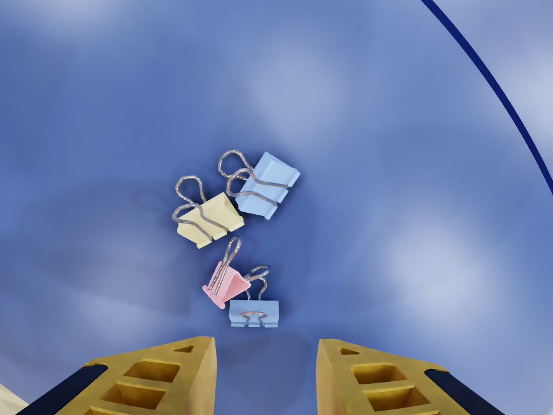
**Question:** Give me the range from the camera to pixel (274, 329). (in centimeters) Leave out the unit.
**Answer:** 10.3

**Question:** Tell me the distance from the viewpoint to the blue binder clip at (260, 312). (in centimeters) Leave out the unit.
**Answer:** 8.3

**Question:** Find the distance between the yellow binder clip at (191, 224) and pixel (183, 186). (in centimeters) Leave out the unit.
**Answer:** 1.2

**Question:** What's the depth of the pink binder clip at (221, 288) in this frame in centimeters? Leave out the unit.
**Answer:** 8.0

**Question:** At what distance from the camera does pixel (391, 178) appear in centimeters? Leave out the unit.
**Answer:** 8.5

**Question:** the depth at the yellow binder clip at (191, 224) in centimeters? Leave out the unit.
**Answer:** 7.7

